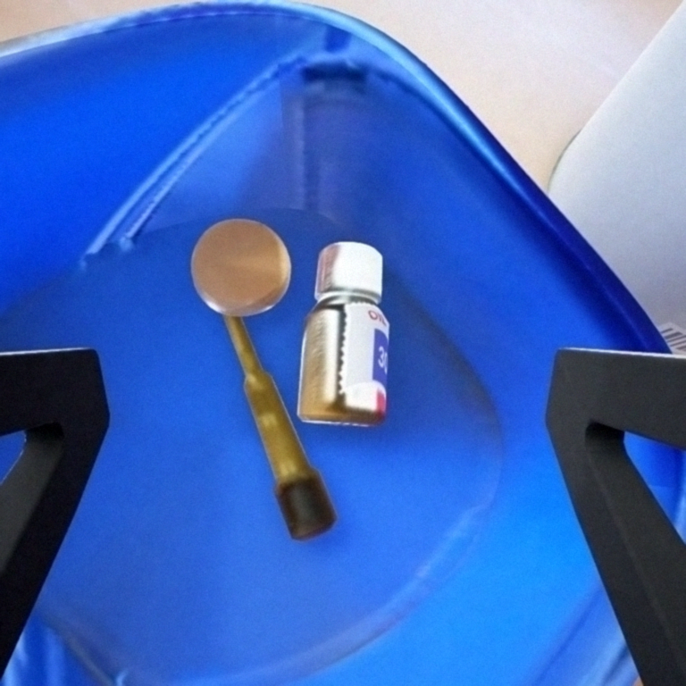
Operator: what is distance of the small bottle at <348, 357> to the camera
I need it in millimetres. Answer in a sentence.
Robot: Relative to the camera, the small bottle at <348, 357> sits at a depth of 197 mm.
Operator: I want to know how far the yellow screwdriver at <297, 512> is from the camera. I need it in millimetres. Answer in a sentence.
Robot: Relative to the camera, the yellow screwdriver at <297, 512> sits at a depth of 202 mm.
Operator: Looking at this photo, what's the depth of the spot at pixel <223, 163>? I need it in millimetres. Answer in a sentence.
Robot: The estimated depth of the spot at pixel <223, 163> from the camera is 205 mm.
